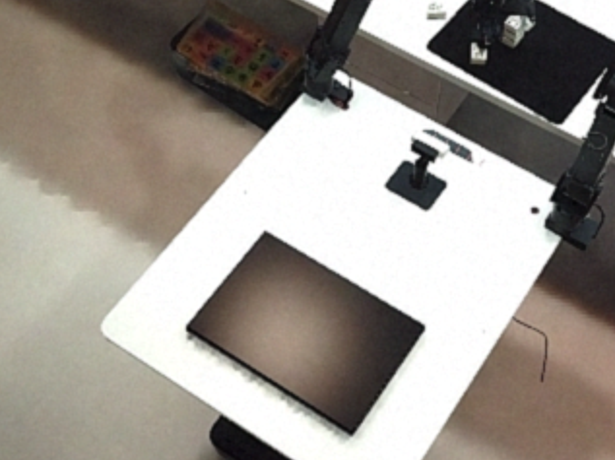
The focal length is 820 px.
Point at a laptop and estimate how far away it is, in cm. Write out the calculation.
Location: (326, 334)
Edge pixels: (225, 277), (389, 382)
Span in the image = √((389 − 225)² + (382 − 277)²) = 195 px
Actual span ≈ 38.1 cm
Depth = focal length × actual span ÷ span in the image = 820 × 38.1 ÷ 195 = 160.2 cm
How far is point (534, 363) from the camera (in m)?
2.384
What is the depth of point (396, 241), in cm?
167.1
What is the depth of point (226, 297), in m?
1.575
